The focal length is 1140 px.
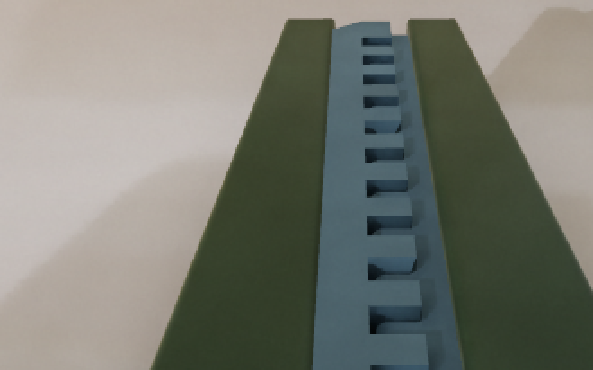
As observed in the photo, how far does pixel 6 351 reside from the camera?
0.291 feet

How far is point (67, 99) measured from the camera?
0.393ft

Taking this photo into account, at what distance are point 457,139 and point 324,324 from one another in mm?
19

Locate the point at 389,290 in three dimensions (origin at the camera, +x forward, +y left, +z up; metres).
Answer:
(0.044, -0.004, -0.004)

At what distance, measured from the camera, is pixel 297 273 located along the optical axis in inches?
1.79

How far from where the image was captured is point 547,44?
12.8 cm

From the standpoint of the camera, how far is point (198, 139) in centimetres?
11.3

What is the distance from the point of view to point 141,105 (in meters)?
0.118

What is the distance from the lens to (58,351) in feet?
0.291

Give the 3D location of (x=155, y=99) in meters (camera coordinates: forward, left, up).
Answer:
(0.119, 0.015, 0.009)

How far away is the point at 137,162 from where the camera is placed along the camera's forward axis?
11.0cm

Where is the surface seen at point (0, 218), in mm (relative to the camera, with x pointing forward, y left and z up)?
(103, 26, -3)

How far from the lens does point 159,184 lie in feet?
0.349
